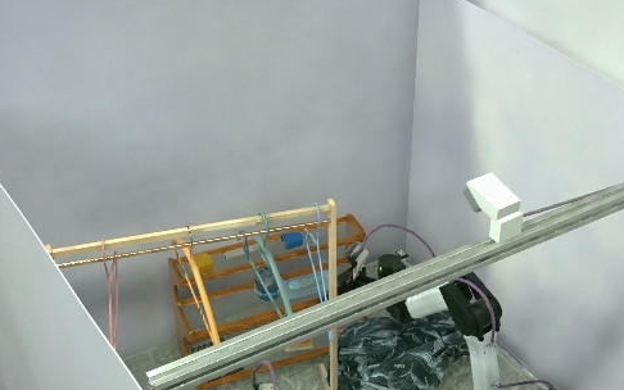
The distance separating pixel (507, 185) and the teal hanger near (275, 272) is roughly 0.70 m.
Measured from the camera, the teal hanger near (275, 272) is 2.19 m away.
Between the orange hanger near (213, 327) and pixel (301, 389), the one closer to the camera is the orange hanger near (213, 327).
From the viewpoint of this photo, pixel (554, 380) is 2.62 m away.
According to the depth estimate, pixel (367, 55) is 2.64 m from the camera.
